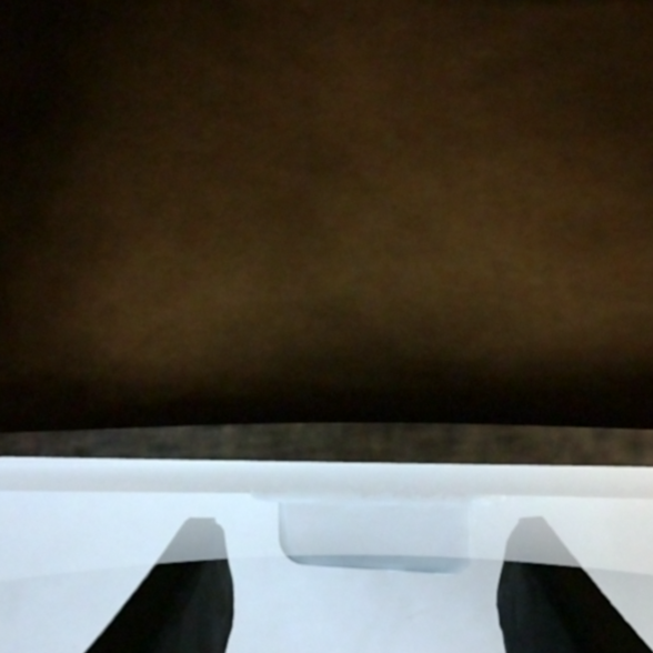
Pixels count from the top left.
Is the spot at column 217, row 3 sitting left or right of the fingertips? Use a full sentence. Relative to the gripper, the spot at column 217, row 3 is on the left.
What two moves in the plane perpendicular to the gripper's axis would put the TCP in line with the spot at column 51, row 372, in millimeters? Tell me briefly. You'd move 62 mm left and 26 mm up.
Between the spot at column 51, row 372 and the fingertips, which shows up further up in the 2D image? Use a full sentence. In the 2D image, the spot at column 51, row 372 appears further up.
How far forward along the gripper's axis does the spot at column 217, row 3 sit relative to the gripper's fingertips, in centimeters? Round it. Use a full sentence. The forward distance from the fingertips along the approach axis to the spot at column 217, row 3 is 7 cm.
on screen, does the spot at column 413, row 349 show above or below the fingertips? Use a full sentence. In the picture, the spot at column 413, row 349 is above the fingertips.
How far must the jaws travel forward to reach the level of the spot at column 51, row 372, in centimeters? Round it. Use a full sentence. Counting only the direction the gripper points, the spot at column 51, row 372 is ahead of the jaw tips by 2 cm.
